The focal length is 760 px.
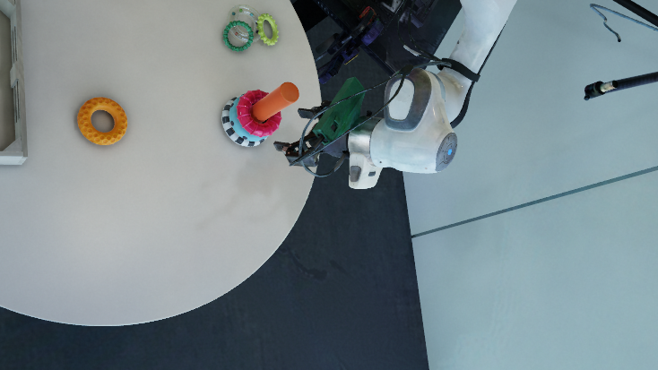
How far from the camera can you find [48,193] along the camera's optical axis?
130.4 cm

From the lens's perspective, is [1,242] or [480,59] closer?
[1,242]

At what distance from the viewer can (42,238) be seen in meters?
1.28

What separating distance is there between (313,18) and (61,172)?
0.92 metres

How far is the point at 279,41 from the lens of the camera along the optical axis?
1633 millimetres

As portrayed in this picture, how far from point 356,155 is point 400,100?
130mm

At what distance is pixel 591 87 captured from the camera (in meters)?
1.57

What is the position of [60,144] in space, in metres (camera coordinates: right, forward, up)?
(-0.472, 1.333, 0.071)

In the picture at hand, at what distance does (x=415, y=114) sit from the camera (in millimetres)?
1270

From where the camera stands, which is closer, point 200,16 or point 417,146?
point 417,146

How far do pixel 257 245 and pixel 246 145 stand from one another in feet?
0.66

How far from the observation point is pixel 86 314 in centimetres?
129.2

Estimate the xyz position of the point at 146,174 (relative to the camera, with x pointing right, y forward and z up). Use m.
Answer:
(-0.338, 1.406, 0.020)

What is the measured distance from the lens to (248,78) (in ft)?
5.15

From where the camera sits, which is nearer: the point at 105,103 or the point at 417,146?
the point at 417,146

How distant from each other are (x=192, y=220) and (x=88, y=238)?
0.648 ft

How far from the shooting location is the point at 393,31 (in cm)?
188.7
